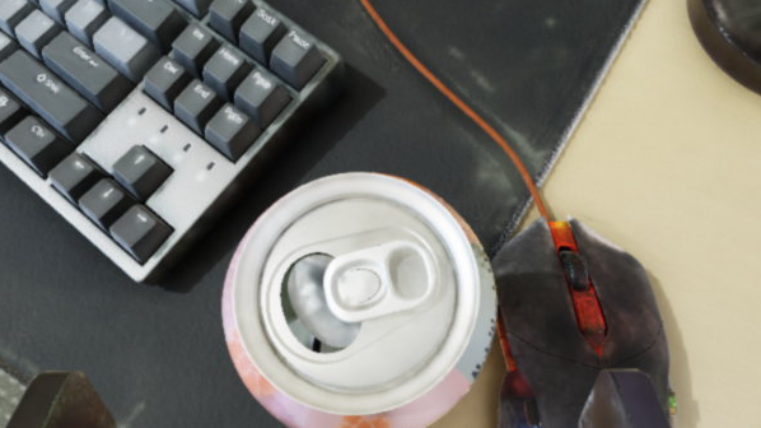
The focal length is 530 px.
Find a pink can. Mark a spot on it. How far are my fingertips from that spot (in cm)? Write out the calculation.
Where the fingertips would meet: pixel (347, 340), depth ≈ 10.4 cm
Pink can: pixel (405, 284), depth ≈ 11.8 cm
Ahead = object depth − fingertip depth = 11.8 − 10.4 = 1.4 cm
Right of the fingertips ≈ 1.2 cm
Down from the fingertips ≈ -0.9 cm
Straight-line distance = √(ahead² + right² + down²) = √(1.4² + 1.2² + (-0.9)²) = 2.1 cm
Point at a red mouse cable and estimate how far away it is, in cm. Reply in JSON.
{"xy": [415, 63], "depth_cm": 26.6}
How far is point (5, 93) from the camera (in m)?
0.237
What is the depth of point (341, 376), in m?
0.112
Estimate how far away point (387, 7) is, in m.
0.282
